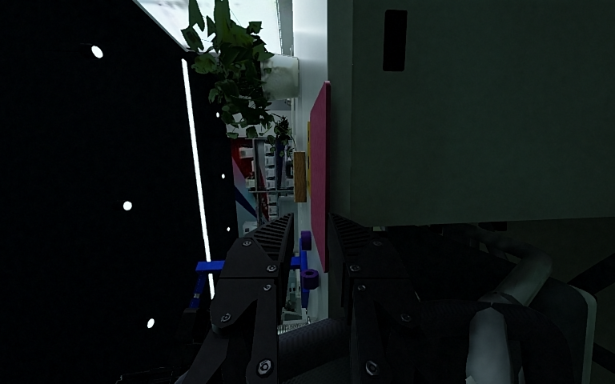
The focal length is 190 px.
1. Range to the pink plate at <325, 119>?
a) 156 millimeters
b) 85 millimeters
a
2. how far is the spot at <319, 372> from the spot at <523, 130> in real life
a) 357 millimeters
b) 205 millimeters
a
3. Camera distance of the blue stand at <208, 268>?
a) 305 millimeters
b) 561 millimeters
b
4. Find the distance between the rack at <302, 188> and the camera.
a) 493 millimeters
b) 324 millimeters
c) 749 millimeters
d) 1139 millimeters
a
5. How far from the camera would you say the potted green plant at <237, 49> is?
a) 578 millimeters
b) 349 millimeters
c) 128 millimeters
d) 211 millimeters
a
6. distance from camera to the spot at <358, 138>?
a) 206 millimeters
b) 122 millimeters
a
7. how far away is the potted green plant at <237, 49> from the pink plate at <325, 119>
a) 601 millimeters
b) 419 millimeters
a
